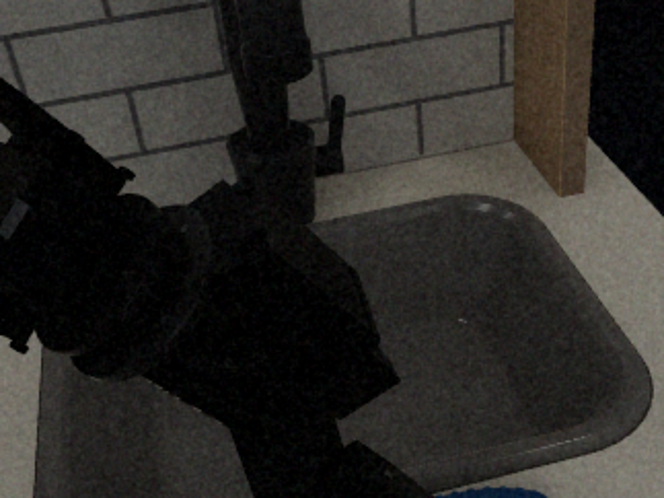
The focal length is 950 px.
Camera distance of point column 342, row 293? Roughly is fine.
23 cm

How far are point column 342, row 293 and point column 220, row 445 from each other? Roughly is fine.
26 cm

how far point column 650, row 89 from point column 315, row 42
Roughly is fine.
135 cm

So how far is point column 297, row 225 from point column 239, row 359? Roughly is fine.
4 cm

